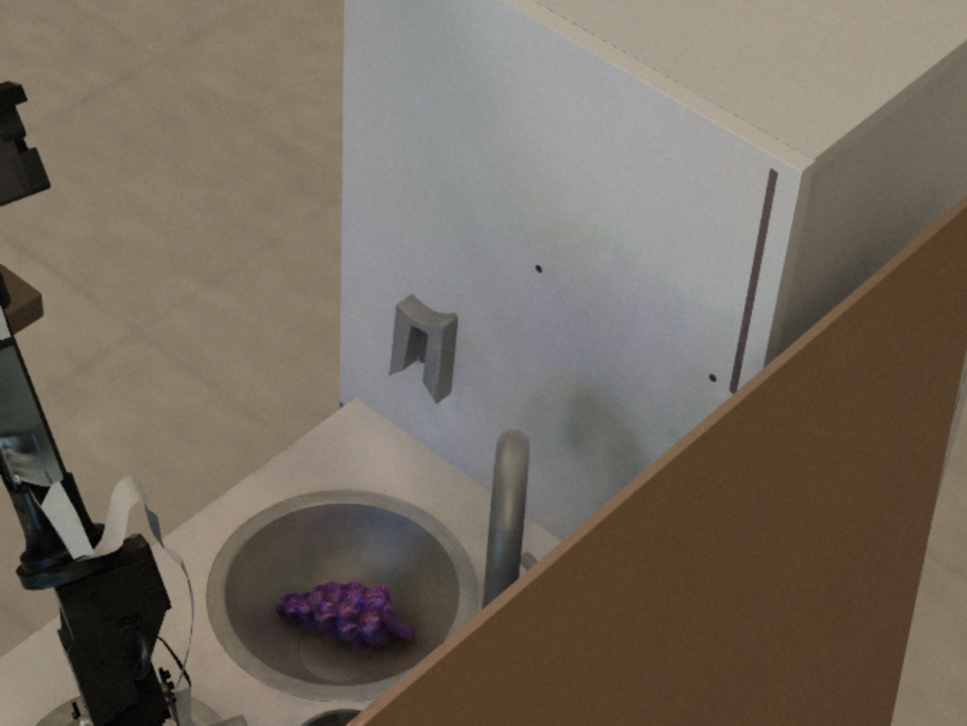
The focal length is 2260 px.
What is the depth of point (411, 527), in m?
1.42
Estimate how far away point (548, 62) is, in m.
1.19
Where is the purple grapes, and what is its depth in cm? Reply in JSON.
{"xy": [342, 610], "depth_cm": 138.2}
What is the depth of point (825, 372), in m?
1.15
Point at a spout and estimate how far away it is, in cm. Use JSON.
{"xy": [507, 446], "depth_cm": 124.2}
